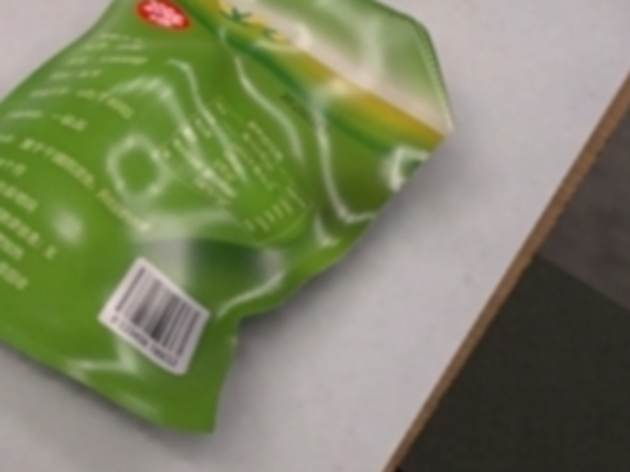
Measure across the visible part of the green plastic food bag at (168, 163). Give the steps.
Actual size: about 13.3 cm
Endpoints: (43, 64), (311, 276)
Apparent size = sqrt((311 - 43)^2 + (276 - 64)^2) = 342 px
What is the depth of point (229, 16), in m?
0.448
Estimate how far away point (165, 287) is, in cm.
35.6
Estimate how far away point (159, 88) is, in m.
0.392
